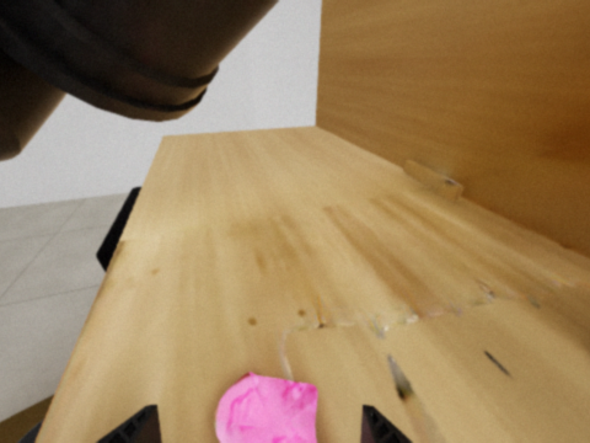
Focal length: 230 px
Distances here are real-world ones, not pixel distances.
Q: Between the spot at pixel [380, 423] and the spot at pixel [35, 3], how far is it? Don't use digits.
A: One hundred seventy millimetres
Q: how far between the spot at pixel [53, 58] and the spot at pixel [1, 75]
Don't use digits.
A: Forty-three millimetres
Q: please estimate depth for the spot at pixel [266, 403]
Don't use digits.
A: One hundred thirty-two millimetres
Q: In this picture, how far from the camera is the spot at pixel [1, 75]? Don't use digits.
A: Ninety millimetres
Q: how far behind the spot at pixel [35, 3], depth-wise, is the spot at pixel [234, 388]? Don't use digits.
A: Seventy-five millimetres
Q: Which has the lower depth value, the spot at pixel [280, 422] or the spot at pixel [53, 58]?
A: The spot at pixel [53, 58]
